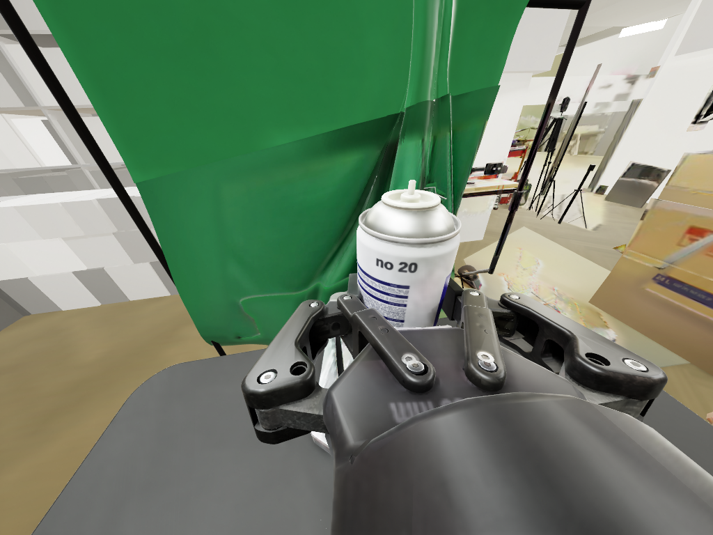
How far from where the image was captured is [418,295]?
0.12 meters

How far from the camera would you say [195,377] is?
305mm

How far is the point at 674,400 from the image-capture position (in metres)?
0.25

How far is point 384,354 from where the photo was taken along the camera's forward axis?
7.6 cm

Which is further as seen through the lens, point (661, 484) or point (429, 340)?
point (429, 340)

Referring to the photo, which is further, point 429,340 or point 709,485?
point 429,340

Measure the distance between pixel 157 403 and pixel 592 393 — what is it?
422 millimetres

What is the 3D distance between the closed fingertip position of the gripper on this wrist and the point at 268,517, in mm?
242

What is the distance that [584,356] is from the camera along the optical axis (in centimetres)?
7.4

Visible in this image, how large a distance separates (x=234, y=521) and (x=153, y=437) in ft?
0.47

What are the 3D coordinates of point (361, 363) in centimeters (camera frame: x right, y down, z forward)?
(0.2, 3.6, 7.8)

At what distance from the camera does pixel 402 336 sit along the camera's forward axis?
82 mm

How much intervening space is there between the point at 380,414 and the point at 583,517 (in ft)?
0.14

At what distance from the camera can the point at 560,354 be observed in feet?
0.33

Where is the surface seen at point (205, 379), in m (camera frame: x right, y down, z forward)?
(-0.218, 0.161, 0.303)

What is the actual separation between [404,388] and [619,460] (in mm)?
47

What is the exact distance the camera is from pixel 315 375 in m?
0.07

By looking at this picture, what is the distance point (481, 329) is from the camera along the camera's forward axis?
0.08 meters

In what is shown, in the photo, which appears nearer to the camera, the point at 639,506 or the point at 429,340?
the point at 639,506

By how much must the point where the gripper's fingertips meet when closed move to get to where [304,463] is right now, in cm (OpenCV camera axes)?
(-8.5, 19.4, 4.8)

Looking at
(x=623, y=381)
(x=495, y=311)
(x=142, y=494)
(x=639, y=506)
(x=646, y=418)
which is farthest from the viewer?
(x=646, y=418)

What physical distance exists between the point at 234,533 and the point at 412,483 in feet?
0.90

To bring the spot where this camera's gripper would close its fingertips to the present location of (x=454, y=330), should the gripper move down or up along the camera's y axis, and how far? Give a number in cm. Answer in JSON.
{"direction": "down", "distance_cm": 1.8}

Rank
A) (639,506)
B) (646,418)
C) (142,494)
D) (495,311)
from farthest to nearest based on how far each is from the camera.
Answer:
(646,418) > (142,494) > (495,311) > (639,506)

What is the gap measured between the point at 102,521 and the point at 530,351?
15.06 inches

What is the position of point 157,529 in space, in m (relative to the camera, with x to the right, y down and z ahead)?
(-0.177, 0.233, 0.187)

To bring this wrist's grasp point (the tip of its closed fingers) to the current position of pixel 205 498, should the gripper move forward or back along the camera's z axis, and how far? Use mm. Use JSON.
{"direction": "forward", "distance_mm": 30}
